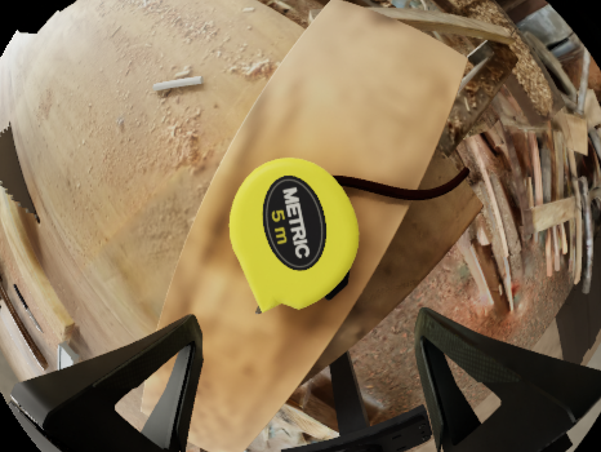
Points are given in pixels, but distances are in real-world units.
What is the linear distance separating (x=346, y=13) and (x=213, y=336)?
293mm

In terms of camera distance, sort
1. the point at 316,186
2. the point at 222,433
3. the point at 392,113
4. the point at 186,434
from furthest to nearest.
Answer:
the point at 222,433
the point at 392,113
the point at 316,186
the point at 186,434

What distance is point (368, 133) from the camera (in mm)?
159

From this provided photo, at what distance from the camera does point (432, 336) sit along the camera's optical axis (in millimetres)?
74

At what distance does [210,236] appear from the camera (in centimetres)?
16.9

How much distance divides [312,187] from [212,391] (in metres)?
0.208

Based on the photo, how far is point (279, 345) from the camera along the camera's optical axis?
0.176 meters

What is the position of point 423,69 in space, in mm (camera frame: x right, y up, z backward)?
(100, 129, -152)

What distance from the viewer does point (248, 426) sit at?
18.8 cm

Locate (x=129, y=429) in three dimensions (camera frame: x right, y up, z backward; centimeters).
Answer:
(-5.1, -5.9, -4.0)

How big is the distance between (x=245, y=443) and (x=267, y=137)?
31.0 centimetres

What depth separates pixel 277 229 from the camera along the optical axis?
5.16 inches

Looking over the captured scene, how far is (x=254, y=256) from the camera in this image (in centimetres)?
13.3

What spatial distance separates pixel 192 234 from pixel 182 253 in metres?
0.018

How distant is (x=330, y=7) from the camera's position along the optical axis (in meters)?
0.148

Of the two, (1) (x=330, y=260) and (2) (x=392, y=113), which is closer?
(1) (x=330, y=260)

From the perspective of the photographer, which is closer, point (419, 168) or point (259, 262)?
point (259, 262)
